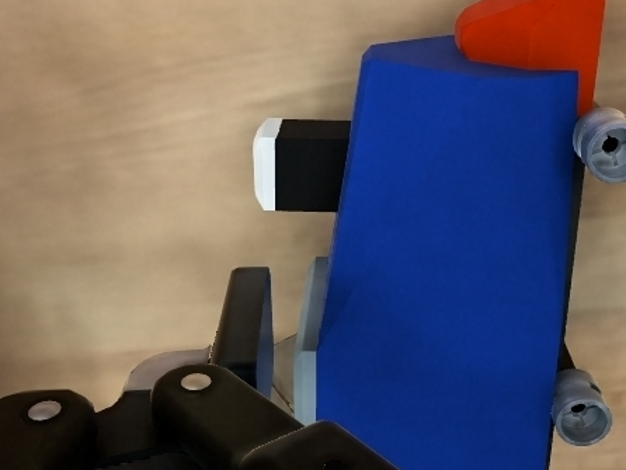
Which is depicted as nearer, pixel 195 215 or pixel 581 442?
pixel 581 442

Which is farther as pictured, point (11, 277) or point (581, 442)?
point (11, 277)

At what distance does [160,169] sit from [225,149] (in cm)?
1.7

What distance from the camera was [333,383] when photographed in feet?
0.57

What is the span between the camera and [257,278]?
148 millimetres

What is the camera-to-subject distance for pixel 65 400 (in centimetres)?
10.9

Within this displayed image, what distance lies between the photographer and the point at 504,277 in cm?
16.3

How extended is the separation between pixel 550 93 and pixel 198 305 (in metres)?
0.11

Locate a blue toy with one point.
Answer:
[497, 220]

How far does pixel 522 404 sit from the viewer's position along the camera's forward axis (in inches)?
6.81

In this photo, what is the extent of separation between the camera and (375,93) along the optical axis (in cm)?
16.4

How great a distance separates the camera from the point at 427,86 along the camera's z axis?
0.512 feet

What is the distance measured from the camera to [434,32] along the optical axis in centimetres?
19.8

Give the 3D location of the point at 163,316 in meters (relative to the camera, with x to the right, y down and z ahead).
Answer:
(-0.039, 0.021, 0.228)

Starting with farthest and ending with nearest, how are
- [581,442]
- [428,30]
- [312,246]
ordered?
1. [312,246]
2. [428,30]
3. [581,442]

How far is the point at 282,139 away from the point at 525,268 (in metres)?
0.05

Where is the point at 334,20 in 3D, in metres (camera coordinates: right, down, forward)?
(0.005, -0.050, 0.197)

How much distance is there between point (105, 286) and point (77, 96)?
0.166 ft
